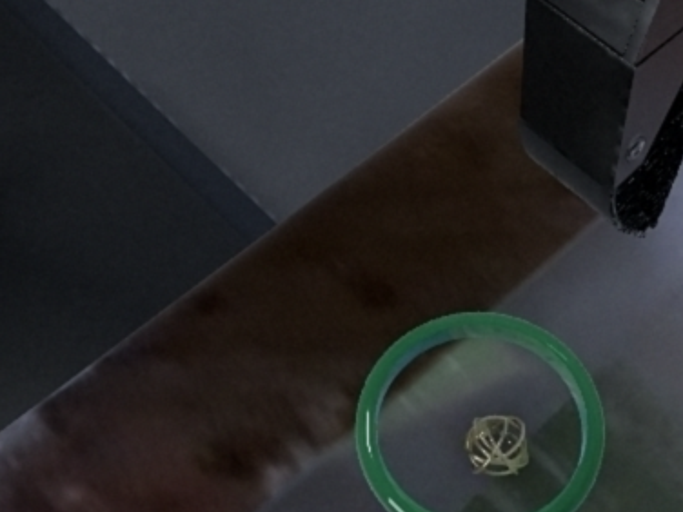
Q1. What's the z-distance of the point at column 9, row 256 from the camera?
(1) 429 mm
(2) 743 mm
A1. 2

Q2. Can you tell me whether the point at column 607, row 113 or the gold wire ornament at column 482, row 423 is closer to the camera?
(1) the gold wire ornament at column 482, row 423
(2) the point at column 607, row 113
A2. 2

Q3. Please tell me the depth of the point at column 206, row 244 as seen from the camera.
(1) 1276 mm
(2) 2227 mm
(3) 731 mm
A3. 3

